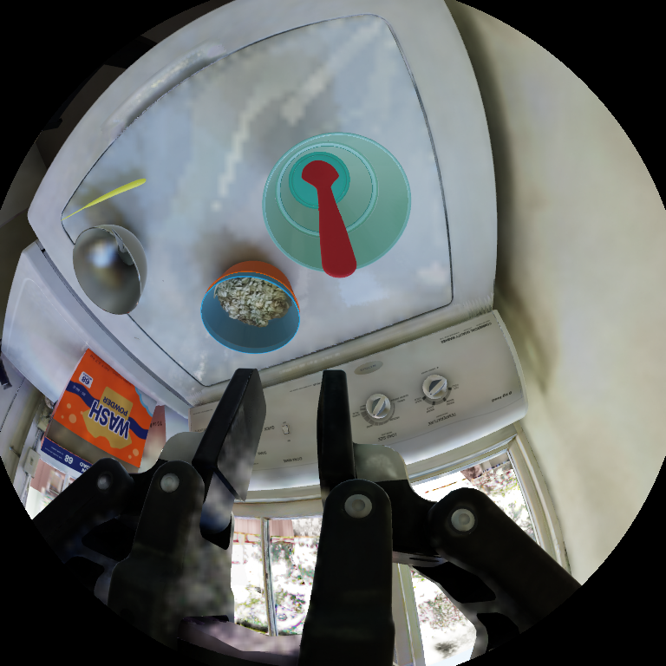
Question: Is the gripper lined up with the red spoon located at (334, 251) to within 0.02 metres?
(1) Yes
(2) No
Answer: (2) No

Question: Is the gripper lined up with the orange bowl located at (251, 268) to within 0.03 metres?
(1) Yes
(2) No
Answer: (2) No

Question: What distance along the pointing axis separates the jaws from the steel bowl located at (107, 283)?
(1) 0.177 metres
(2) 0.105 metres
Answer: (1) 0.177 metres

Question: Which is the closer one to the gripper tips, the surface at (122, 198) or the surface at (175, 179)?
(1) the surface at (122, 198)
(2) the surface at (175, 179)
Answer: (2) the surface at (175, 179)

